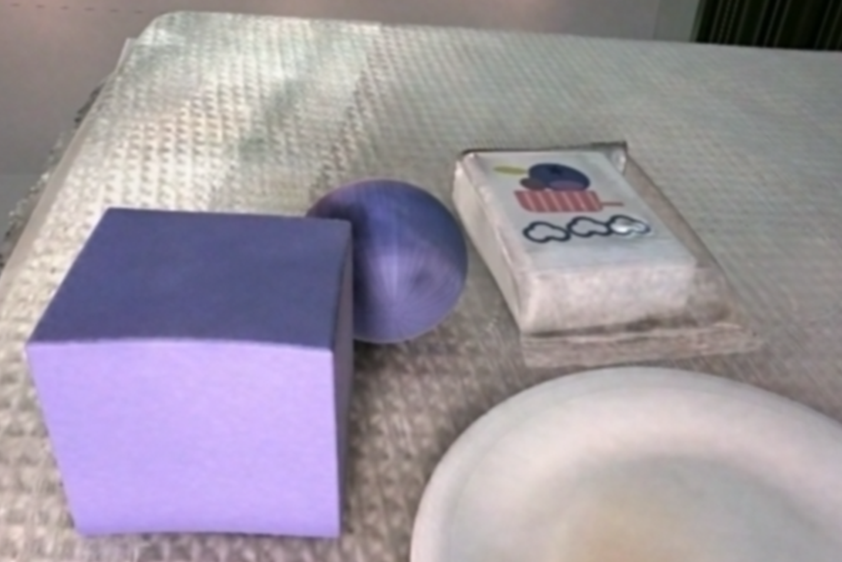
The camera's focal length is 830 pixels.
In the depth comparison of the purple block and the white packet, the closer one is the purple block.
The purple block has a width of eight centimetres.
